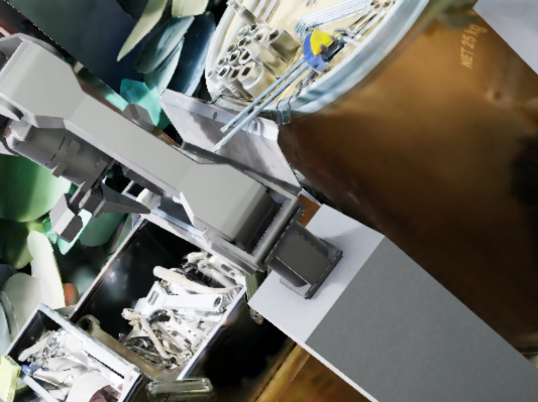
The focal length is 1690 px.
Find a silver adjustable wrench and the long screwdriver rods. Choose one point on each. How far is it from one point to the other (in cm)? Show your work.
Silver adjustable wrench: pixel (212, 302), depth ≈ 217.2 cm
Long screwdriver rods: pixel (231, 133), depth ≈ 204.6 cm
Gap in the image plane ≈ 21.5 cm
Depth gap = 217.2 - 204.6 = 12.6 cm
Distance = sqrt(gap in the image plane^2 + depth gap^2) = sqrt(21.5^2 + 12.6^2) = 24.9 cm
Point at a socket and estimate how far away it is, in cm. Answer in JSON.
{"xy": [275, 64], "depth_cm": 215.1}
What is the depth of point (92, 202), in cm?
209.6
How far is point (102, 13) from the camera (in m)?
2.959
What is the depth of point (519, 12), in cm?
183.7
